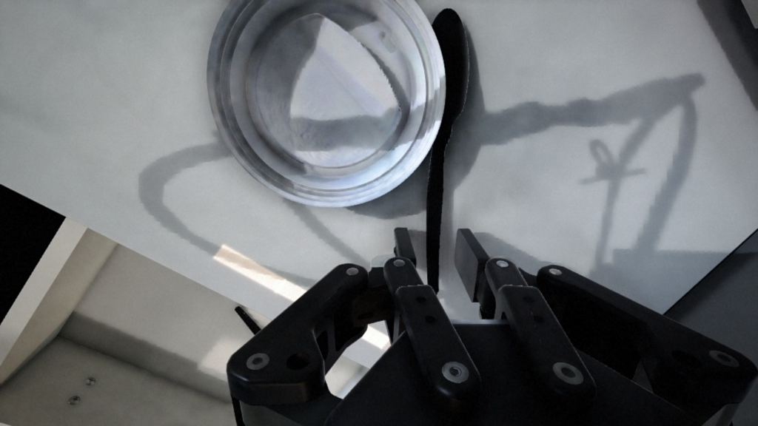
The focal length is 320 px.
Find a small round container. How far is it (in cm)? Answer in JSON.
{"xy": [349, 102], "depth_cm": 14.6}
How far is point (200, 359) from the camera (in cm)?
35.9
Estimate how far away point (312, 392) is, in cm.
7.8
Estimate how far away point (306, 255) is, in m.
0.171
